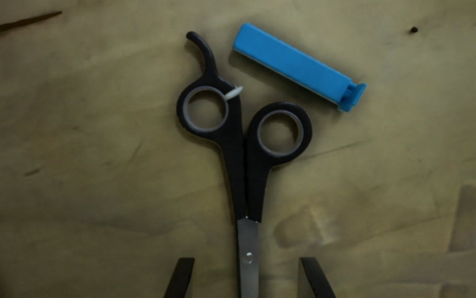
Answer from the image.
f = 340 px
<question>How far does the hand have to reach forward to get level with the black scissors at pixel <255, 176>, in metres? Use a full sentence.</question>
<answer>Only counting the approach direction, the black scissors at pixel <255, 176> is forward of the fingertip plane by 0.029 metres.</answer>
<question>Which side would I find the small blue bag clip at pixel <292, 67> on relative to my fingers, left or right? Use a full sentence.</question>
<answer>The small blue bag clip at pixel <292, 67> lies to the gripper's right.</answer>
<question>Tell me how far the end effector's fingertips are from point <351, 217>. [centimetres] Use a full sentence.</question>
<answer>Point <351, 217> lies roughly 6.4 centimetres from the fingertips.</answer>
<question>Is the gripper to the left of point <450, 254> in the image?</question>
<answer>yes</answer>
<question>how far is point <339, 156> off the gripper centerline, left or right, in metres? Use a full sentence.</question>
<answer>The side-to-side move that centers the gripper on point <339, 156> is 0.045 metres right.</answer>
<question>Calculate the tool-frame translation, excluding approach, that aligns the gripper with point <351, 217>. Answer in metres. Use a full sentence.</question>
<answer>Aligning the claw with point <351, 217> in the gripper's own frame takes 0.052 metres right and 0.012 metres up.</answer>
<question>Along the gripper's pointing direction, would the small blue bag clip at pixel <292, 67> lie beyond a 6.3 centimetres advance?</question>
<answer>no</answer>
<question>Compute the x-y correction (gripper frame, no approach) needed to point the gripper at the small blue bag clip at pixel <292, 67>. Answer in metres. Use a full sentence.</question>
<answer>To line the gripper up with the small blue bag clip at pixel <292, 67> in its own frame, it should move 0.020 metres right and 0.082 metres up.</answer>
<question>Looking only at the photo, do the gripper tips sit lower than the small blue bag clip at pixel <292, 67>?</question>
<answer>Yes.</answer>
